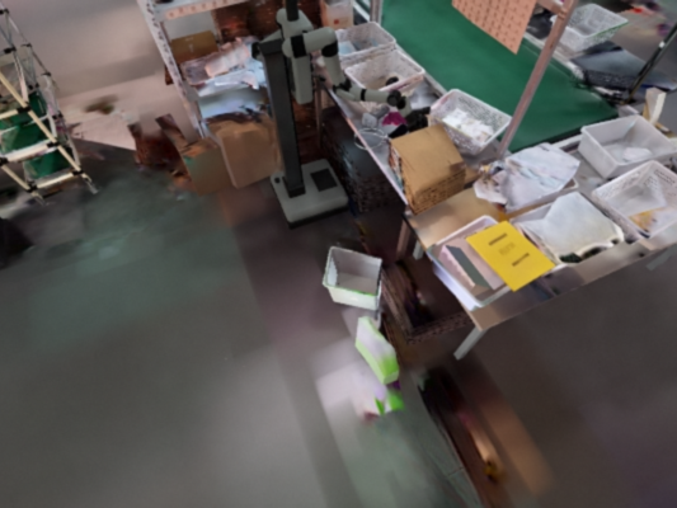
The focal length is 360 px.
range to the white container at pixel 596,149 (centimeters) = 195
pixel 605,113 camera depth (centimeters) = 217
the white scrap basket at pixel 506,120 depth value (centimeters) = 199
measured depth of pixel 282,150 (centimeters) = 228
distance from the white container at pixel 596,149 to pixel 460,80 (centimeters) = 91
